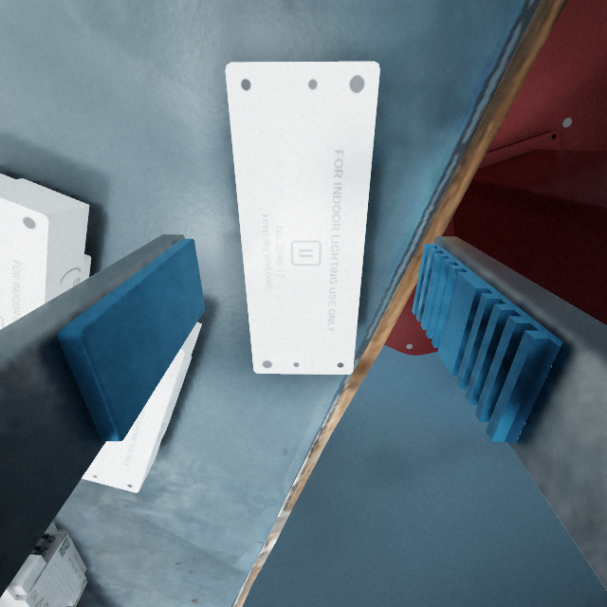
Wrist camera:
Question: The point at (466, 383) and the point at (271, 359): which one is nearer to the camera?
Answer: The point at (466, 383).

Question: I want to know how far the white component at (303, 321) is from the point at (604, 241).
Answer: About 25.5 cm.

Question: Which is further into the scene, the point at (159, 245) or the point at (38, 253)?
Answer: The point at (38, 253).

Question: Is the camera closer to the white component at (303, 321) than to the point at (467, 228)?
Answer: Yes.

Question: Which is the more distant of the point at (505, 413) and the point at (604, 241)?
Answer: The point at (604, 241).

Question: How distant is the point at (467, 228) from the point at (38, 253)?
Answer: About 48.9 cm.

